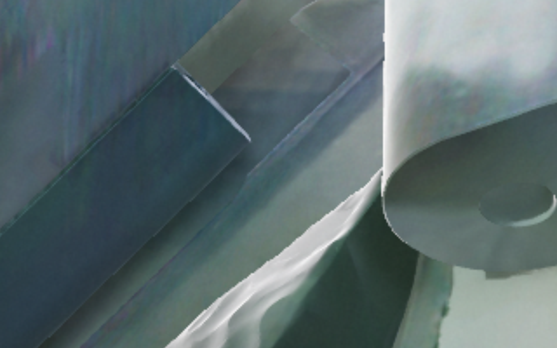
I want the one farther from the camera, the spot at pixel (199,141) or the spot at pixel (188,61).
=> The spot at pixel (188,61)
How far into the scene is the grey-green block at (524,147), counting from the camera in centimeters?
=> Around 46.1 centimetres
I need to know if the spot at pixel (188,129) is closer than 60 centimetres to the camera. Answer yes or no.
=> No
